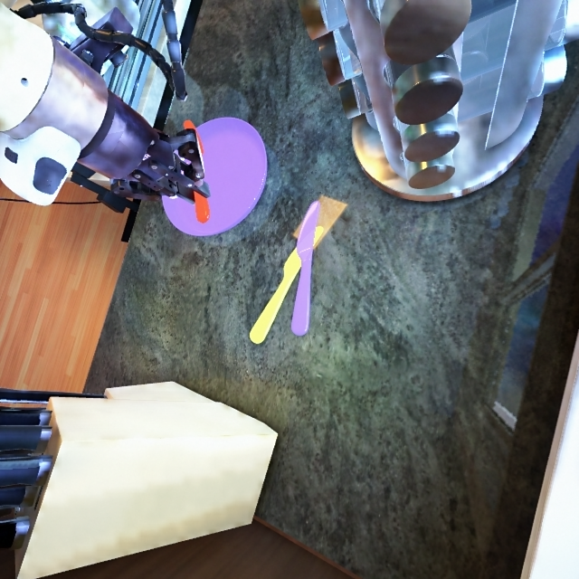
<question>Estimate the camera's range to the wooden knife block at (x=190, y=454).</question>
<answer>33.2 cm</answer>
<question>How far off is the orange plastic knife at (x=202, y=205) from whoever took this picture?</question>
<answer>47.1 cm</answer>
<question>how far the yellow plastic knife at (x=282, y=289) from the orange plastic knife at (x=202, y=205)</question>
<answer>16.3 cm</answer>
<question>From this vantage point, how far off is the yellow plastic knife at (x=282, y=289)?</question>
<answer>44.3 cm</answer>
